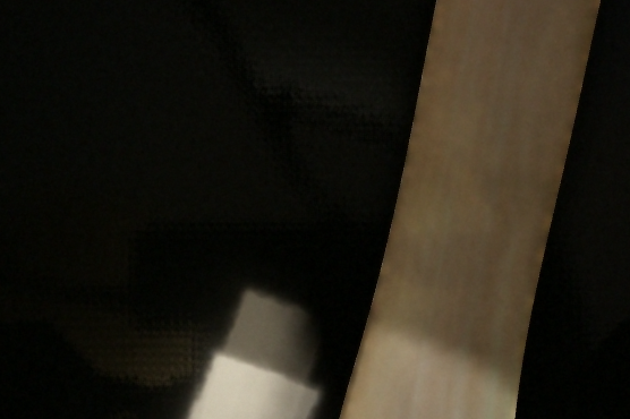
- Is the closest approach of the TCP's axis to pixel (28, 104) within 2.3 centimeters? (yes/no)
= No.
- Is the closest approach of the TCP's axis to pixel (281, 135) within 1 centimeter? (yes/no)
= No.
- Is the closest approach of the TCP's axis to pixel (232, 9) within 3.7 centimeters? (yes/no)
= No.
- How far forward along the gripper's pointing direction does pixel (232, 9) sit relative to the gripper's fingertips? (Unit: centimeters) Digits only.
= 1.3
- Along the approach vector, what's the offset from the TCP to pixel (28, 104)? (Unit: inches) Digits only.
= 0.3
